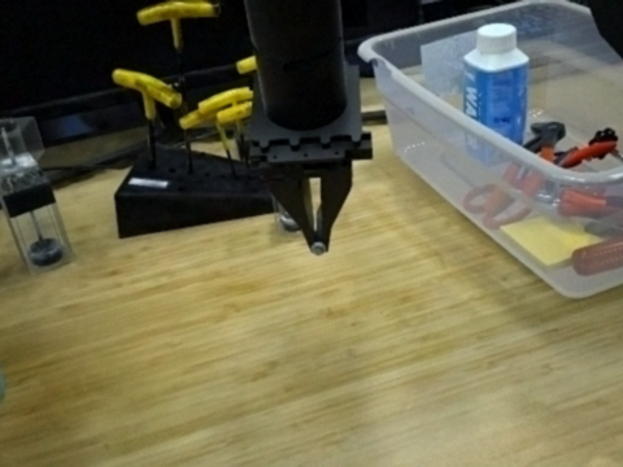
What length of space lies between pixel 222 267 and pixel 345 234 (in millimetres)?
130

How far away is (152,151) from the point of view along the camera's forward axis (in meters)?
0.851

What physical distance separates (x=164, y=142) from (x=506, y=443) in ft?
2.054

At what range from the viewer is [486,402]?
575mm

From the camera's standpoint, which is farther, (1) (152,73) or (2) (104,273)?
(1) (152,73)

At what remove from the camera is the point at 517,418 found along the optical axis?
0.559 meters

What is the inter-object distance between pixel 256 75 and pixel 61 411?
0.307 m

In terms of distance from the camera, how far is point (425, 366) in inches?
24.22

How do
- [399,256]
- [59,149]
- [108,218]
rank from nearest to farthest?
[399,256]
[108,218]
[59,149]

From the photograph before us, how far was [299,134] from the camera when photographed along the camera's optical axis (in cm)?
50.3

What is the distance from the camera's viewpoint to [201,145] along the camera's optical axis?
1.006 meters

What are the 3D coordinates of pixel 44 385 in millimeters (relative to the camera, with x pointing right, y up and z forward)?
(-222, -127, 644)

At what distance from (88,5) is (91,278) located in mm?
349

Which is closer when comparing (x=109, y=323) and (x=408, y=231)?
(x=109, y=323)

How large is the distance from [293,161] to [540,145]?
443 millimetres

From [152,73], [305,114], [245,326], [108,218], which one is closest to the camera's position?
[305,114]

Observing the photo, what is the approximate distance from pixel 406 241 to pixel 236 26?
0.385 meters

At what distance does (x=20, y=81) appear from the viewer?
0.922m

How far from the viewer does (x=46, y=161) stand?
1016 mm

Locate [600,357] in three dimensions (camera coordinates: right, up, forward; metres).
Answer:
(0.226, -0.097, 0.603)

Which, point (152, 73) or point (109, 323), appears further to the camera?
point (152, 73)

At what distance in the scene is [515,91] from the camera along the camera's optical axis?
0.823 metres

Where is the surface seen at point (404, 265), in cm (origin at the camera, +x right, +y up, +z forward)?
(8.8, -3.0, 73.4)
